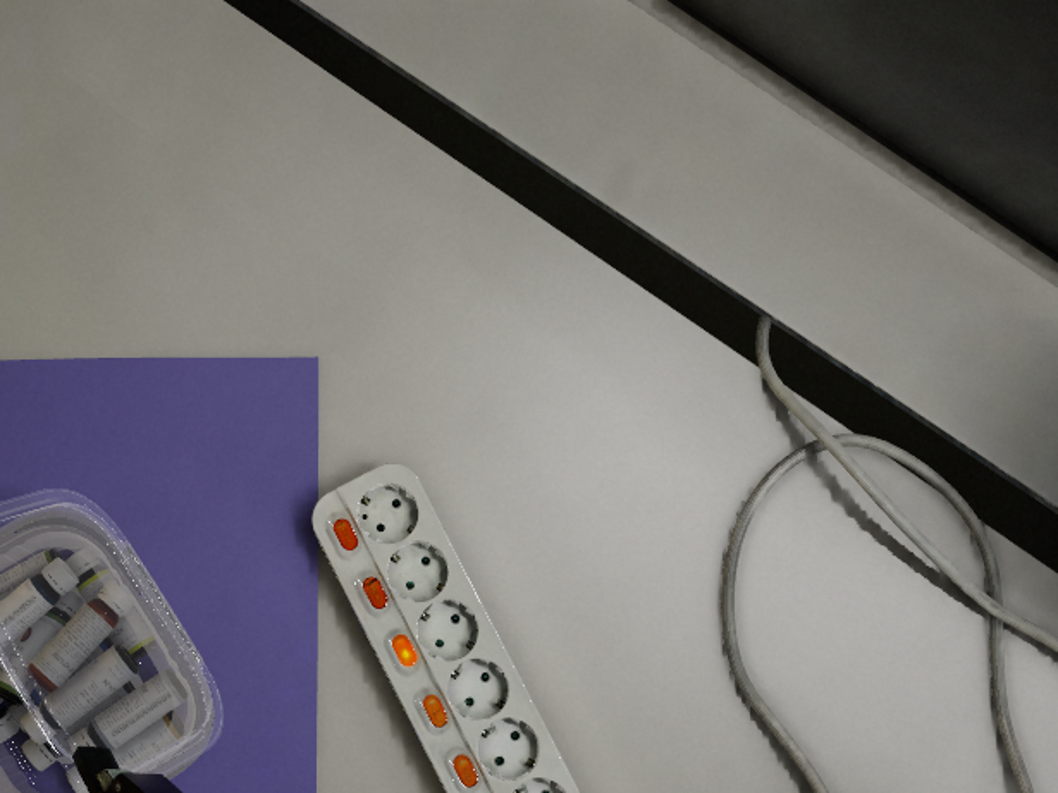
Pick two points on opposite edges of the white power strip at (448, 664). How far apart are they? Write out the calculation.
Actual span ≈ 7.5 cm
Opposite edges: (395, 692), (500, 638)
Apparent span = sqrt((500 - 395)^2 + (692 - 638)^2) = 118 px
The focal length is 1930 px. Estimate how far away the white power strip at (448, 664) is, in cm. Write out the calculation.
Depth = focal length * actual span / apparent span = 1930 * 7.5 / 118 = 122.7 cm
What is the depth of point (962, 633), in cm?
127.2
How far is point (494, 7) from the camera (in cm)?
132.7
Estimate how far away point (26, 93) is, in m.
1.321
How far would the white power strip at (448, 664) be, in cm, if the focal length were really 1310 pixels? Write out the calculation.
Depth = focal length * actual span / apparent span = 1310 * 7.5 / 118 = 83.3 cm
